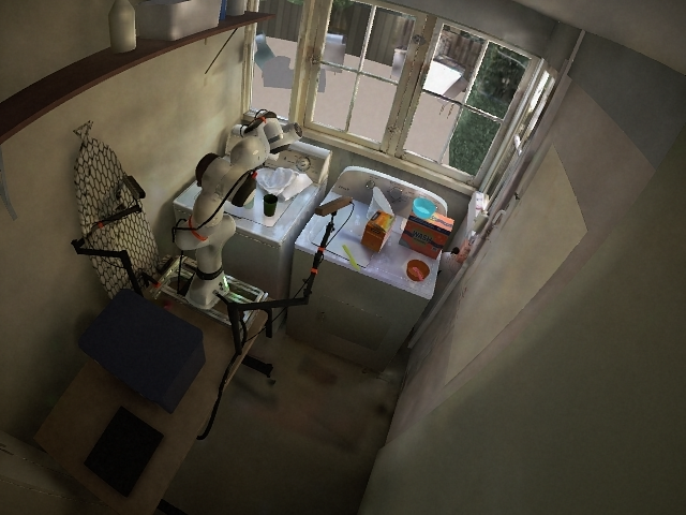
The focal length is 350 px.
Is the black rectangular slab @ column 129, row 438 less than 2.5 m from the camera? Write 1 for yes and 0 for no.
1
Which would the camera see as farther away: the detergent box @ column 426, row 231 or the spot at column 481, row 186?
spot at column 481, row 186
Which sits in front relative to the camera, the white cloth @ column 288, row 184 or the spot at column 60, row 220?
spot at column 60, row 220
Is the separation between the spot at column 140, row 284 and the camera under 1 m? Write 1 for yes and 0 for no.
0
